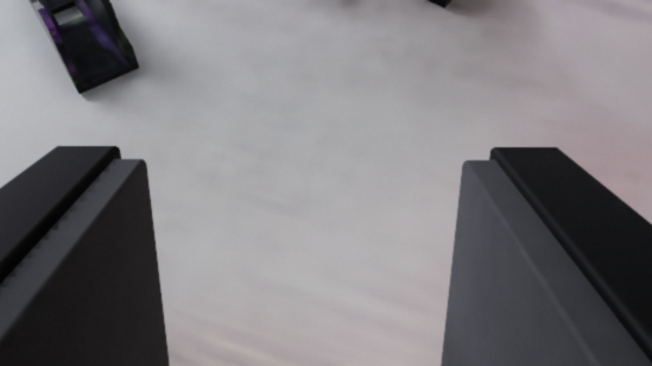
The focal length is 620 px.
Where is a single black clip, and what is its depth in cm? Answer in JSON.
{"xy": [96, 38], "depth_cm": 16.6}
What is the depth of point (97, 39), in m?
0.165
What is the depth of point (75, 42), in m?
0.165
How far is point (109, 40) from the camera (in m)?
0.165
